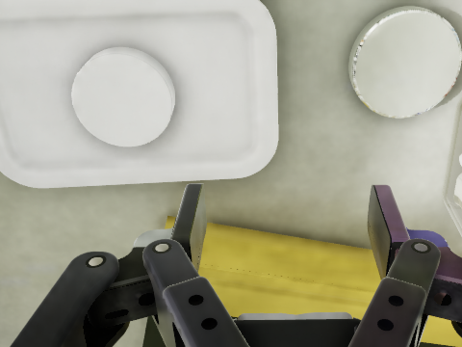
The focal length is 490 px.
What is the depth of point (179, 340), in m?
0.131
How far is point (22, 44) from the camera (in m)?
0.248
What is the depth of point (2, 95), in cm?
26.0
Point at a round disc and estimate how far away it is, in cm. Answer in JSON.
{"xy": [398, 63], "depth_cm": 28.4}
